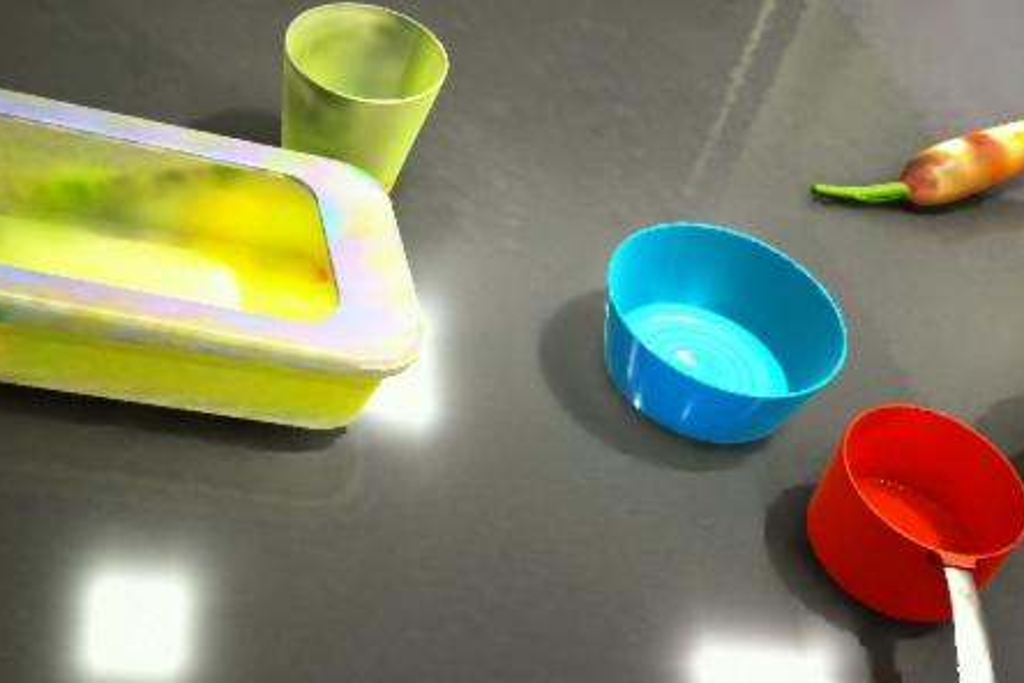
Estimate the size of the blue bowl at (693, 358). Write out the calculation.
Real size: about 11.9 cm
Edges: (625, 242), (795, 412)
Size in the image = sqrt((795 - 625)^2 + (412 - 242)^2) = 240 px
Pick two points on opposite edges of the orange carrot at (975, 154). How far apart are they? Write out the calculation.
Real size: about 3.3 cm
Edges: (969, 134), (987, 187)
Size in the image = sqrt((987 - 969)^2 + (187 - 134)^2) = 56 px
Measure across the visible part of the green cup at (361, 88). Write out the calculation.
Real size: about 7.4 cm
Edges: (283, 56), (426, 116)
Size in the image = sqrt((426 - 283)^2 + (116 - 56)^2) = 155 px
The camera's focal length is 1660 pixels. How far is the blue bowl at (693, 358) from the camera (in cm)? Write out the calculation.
Depth = focal length * real size / size in the image = 1660 * 11.9 / 240 = 82.3 cm
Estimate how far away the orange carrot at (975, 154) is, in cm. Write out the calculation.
Depth = focal length * real size / size in the image = 1660 * 3.3 / 56 = 97.8 cm
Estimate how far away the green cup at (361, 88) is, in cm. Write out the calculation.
Depth = focal length * real size / size in the image = 1660 * 7.4 / 155 = 79.3 cm
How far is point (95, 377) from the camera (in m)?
0.692
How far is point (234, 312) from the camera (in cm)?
68.6
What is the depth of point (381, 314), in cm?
71.1
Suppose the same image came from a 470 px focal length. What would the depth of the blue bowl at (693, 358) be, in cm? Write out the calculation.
Depth = focal length * real size / size in the image = 470 * 11.9 / 240 = 23.3 cm
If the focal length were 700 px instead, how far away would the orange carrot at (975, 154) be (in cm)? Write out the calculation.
Depth = focal length * real size / size in the image = 700 * 3.3 / 56 = 41.2 cm
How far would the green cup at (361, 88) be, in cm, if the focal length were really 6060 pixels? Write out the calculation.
Depth = focal length * real size / size in the image = 6060 * 7.4 / 155 = 289.3 cm
